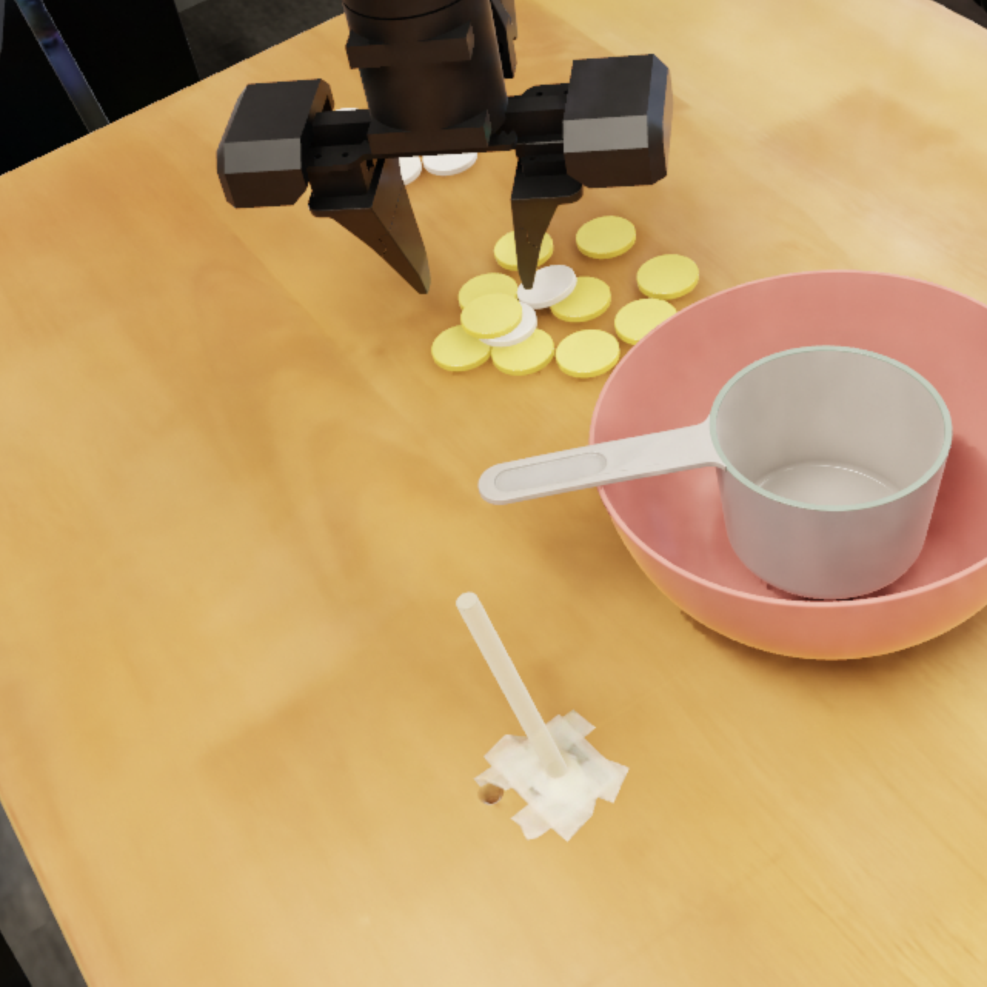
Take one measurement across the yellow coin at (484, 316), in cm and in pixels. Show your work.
Actual span ≈ 2.8 cm
Opposite edges: (460, 320), (521, 312)
Apparent span = √((521 - 460)² + (320 - 312)²) = 62 px
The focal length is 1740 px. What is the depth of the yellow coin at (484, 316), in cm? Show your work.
Distance from the camera = focal length × actual span / apparent span = 1740 × 2.8 / 62 = 78.6 cm
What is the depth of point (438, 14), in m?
0.662
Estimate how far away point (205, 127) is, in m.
0.978
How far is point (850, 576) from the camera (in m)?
0.628
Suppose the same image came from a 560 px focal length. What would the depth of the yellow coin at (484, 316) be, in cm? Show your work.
Distance from the camera = focal length × actual span / apparent span = 560 × 2.8 / 62 = 25.3 cm
